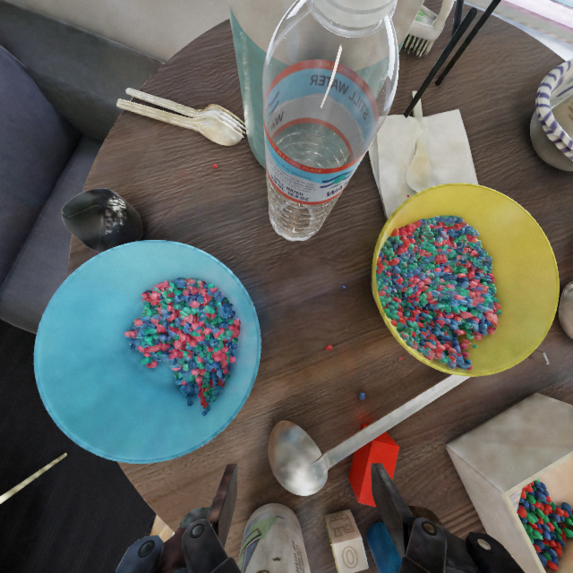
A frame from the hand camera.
Question: How much distance separates the camera from the pebbles at <195, 296>, in inches?
Answer: 8.5 inches

Question: At what distance from the camera does the blue bowl at <89, 351> appear, in inches?
Answer: 7.6 inches

Question: the depth at the long beige utensil at <207, 125>, in inches?
Answer: 9.7 inches

Question: Depth check: is the yellow bowl at <525, 241> in front of the black stand at <472, 12> from the camera's point of view? Answer yes or no.
Answer: no

